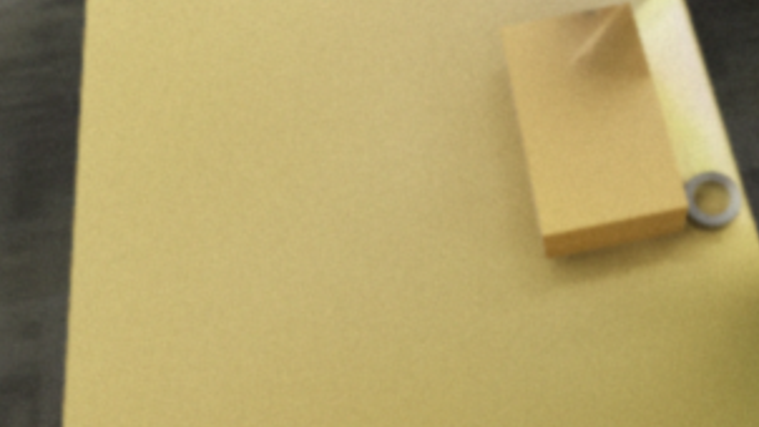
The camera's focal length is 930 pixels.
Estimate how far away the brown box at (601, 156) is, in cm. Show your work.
Physical size ≈ 21.8 cm
Endpoints: (572, 12), (619, 243)
Size in pixels = √((619 − 572)² + (243 − 12)²) = 236 px
Distance from the camera = focal length × physical size / size in pixels = 930 × 21.8 / 236 = 85.9 cm
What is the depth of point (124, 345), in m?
0.821
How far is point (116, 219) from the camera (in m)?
0.878
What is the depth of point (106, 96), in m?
0.942
